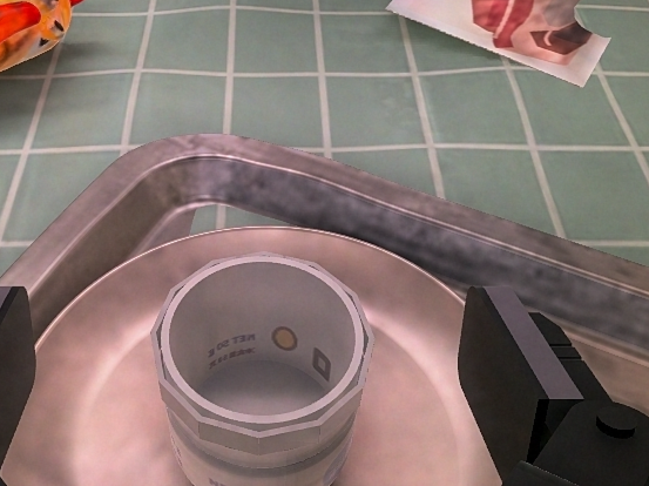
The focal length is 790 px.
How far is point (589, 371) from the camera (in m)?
0.13
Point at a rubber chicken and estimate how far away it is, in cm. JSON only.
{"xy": [6, 32], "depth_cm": 28.7}
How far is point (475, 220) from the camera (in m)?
0.25
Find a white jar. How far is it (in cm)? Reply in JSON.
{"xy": [235, 382], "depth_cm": 21.9}
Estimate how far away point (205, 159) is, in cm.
27.2
